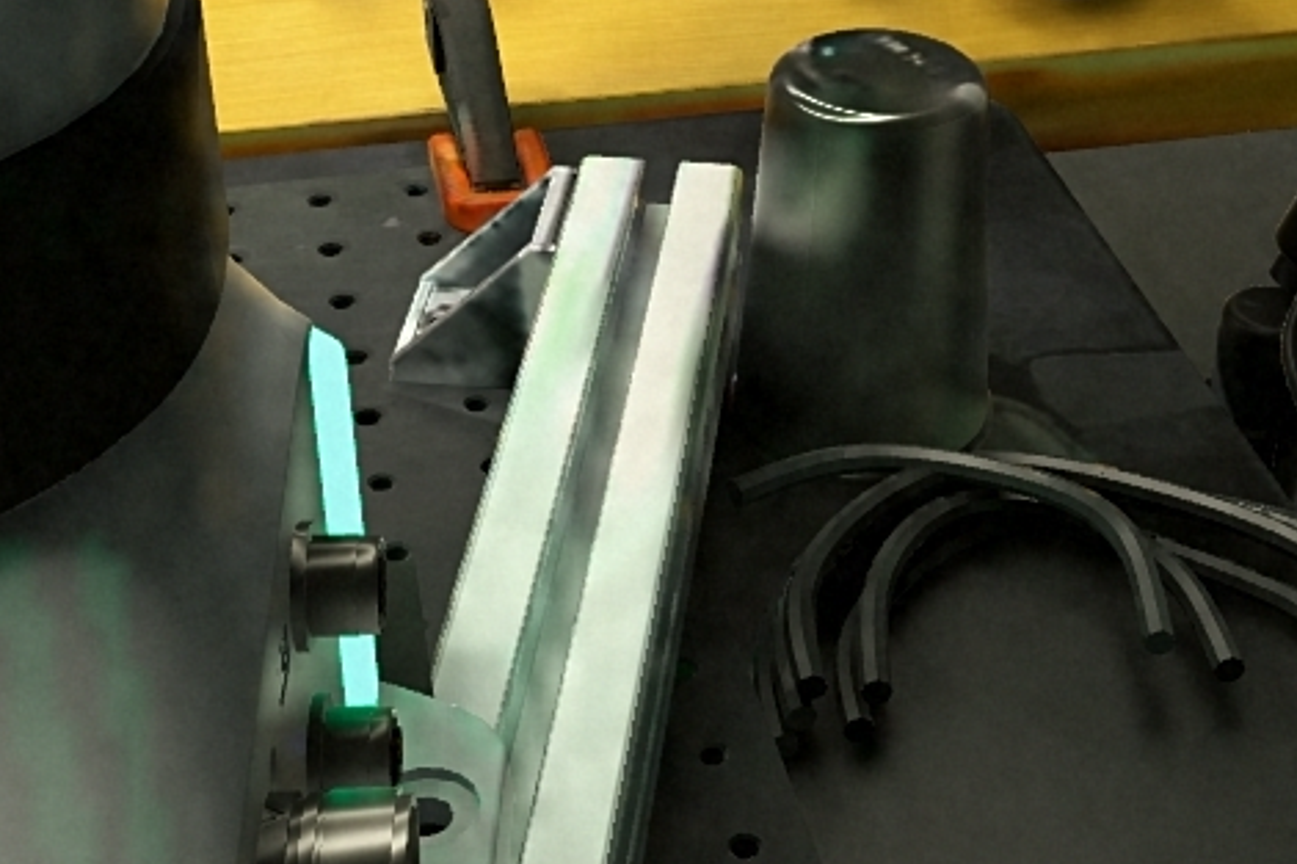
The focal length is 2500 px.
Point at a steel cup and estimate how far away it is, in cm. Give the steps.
Pixel: (887, 241)
Endpoints: (751, 246), (987, 244)
Size in the image = sqrt((987 - 751)^2 + (246 - 244)^2) = 236 px
True size: about 5.4 cm
Depth = focal length * true size / size in the image = 2500 * 5.4 / 236 = 57.2 cm
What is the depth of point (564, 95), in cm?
75.4
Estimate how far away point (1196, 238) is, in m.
2.14
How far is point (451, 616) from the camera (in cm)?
45.6
